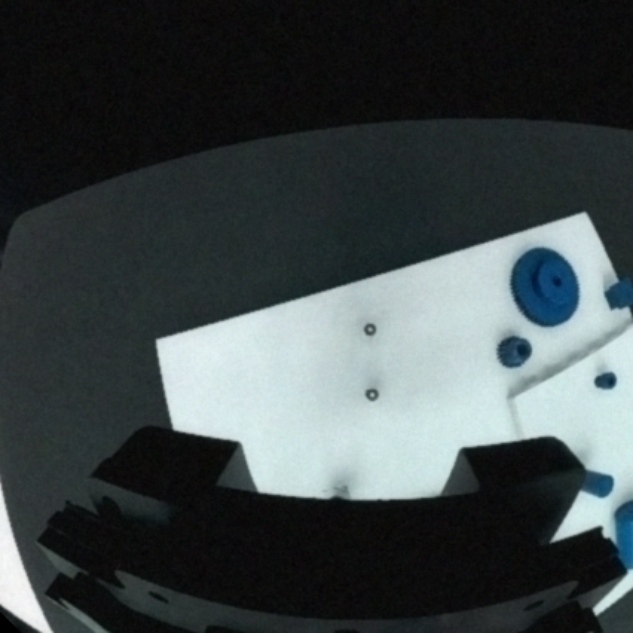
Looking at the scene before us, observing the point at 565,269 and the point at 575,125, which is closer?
the point at 565,269

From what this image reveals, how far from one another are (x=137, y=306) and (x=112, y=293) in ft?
0.110

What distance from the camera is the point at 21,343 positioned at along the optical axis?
257mm

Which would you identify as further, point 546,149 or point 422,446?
point 546,149

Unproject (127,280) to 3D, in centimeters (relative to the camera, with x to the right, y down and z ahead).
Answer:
(-16.5, -2.7, 25.6)

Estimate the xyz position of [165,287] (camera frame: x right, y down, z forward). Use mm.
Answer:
(-123, -21, 251)

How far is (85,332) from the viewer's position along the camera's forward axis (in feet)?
0.822

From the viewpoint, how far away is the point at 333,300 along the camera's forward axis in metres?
0.228

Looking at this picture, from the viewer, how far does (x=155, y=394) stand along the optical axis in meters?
0.233

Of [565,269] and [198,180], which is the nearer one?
[565,269]

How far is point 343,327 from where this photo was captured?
22.4 cm

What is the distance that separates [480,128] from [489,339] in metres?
0.207

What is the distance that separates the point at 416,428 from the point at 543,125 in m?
0.328

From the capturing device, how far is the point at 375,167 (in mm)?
256

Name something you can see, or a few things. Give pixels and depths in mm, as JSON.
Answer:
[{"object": "large blue gear", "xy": [532, 280], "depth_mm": 205}, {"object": "large blue cylinder", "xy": [627, 523], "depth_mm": 141}]

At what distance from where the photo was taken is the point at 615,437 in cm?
16.9

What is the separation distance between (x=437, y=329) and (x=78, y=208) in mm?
369

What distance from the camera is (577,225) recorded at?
22.0cm
